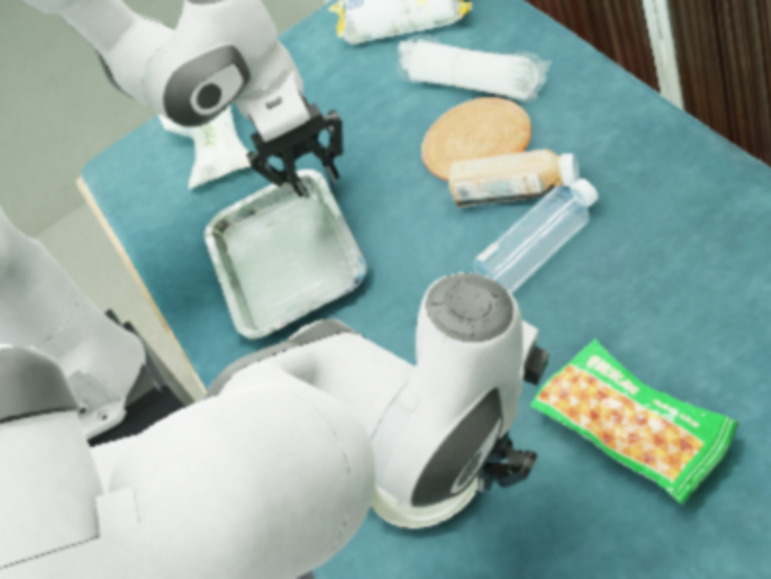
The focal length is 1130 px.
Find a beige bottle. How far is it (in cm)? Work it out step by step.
Pixel: (519, 185)
Opposite edges: (448, 186), (560, 170)
Span in pixels = √((560 - 448)² + (186 - 170)²) = 113 px
Actual span ≈ 14.3 cm
Distance from the camera = focal length × actual span / span in pixels = 1130 × 14.3 / 113 = 143.0 cm
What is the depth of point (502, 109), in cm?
155.9
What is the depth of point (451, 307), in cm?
86.9
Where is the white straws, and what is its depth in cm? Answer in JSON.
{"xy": [410, 65], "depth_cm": 163.1}
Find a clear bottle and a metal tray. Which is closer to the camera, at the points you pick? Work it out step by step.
Clear bottle: at (566, 204), depth ≈ 134.6 cm
Metal tray: at (276, 234), depth ≈ 154.1 cm
Depths: 134.6 < 154.1
Closer to the camera: clear bottle
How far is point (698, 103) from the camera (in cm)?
172.7
